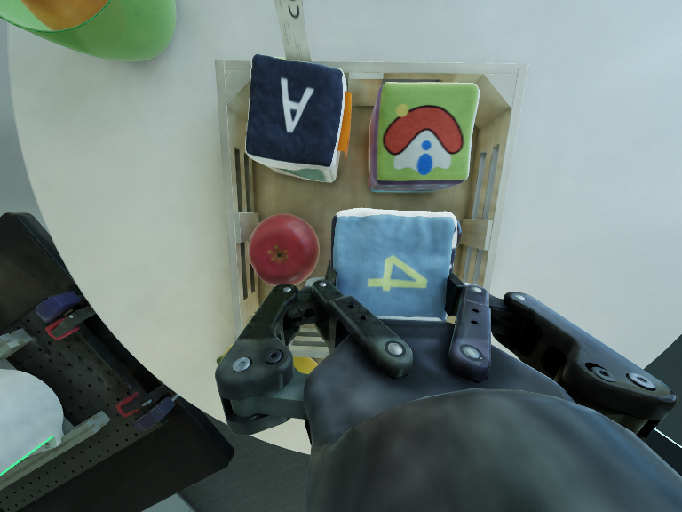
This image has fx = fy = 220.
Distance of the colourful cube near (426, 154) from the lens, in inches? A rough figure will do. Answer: Around 7 in.
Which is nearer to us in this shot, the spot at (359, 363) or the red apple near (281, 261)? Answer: The spot at (359, 363) is nearer.
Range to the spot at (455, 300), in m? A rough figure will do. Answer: The camera is 0.13 m from the spot at (455, 300).
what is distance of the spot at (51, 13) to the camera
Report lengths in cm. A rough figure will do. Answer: It's roughly 18 cm from the lens.
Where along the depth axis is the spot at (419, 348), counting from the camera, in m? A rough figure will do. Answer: It's 0.08 m away.
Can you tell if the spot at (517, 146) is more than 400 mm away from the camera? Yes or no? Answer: No.
